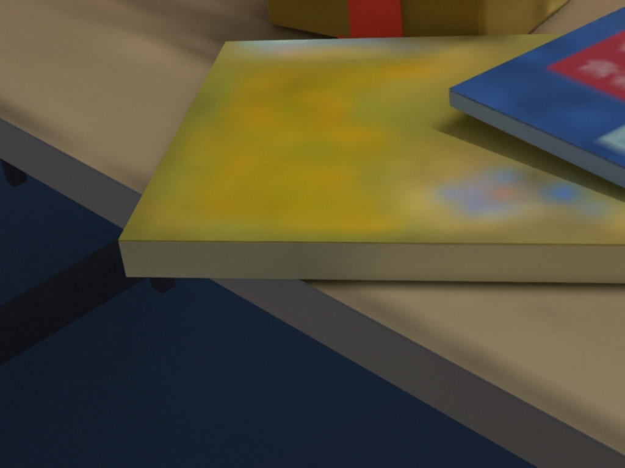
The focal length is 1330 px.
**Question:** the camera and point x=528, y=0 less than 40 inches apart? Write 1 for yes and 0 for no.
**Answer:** 1

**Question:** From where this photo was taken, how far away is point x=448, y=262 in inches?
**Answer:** Approximately 17.5 inches.

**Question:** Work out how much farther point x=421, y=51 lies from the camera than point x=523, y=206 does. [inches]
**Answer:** 4.0 inches farther.

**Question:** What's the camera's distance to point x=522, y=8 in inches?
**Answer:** Maybe 22.9 inches.

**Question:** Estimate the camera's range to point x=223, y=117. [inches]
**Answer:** Around 20.7 inches.

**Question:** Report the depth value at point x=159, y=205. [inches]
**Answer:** 18.8 inches from the camera.

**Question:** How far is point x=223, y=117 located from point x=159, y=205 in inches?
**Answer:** ~2.5 inches

